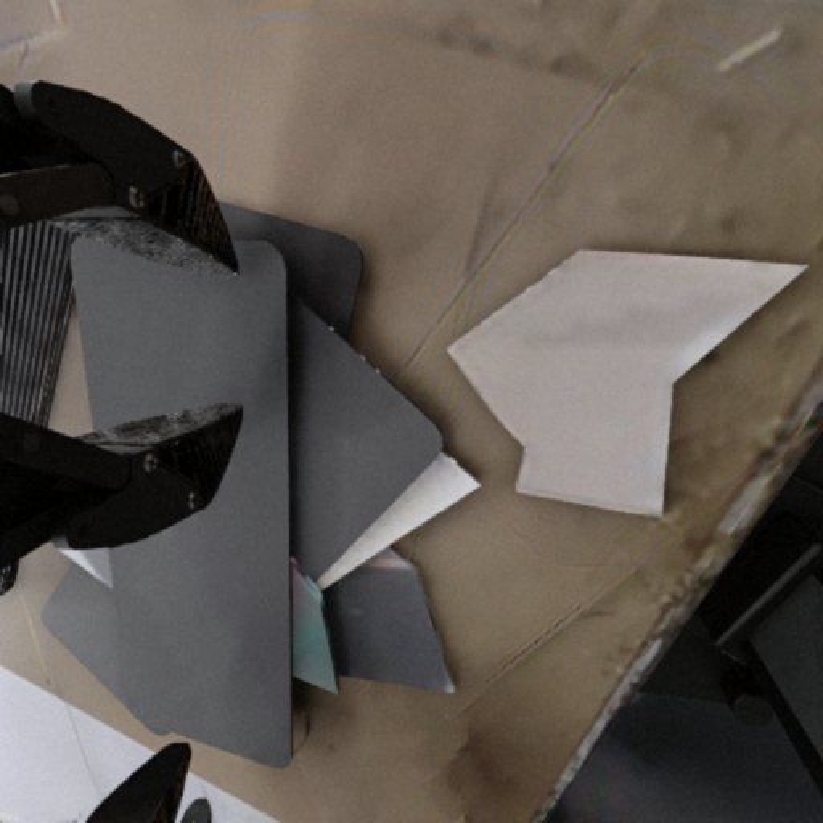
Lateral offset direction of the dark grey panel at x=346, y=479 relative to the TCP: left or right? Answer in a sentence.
Measured against the claw, the dark grey panel at x=346, y=479 lies right.
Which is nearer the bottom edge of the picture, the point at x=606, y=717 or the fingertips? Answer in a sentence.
The point at x=606, y=717 is closer to the bottom edge than the fingertips.
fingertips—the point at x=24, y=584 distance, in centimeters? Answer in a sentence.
Right now, the point at x=24, y=584 is 27.6cm from the gripper tips.
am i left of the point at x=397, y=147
yes
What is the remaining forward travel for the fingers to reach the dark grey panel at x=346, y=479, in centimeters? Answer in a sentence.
The dark grey panel at x=346, y=479 lies ahead of the gripper tips, along the gripper axis, by 2.1cm.
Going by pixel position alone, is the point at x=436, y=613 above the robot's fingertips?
No.
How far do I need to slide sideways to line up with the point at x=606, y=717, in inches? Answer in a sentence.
Centering the tool tip on the point at x=606, y=717 calls for a sideways translation of 6.6in to the right.
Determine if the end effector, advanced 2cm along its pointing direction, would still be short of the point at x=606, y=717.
yes
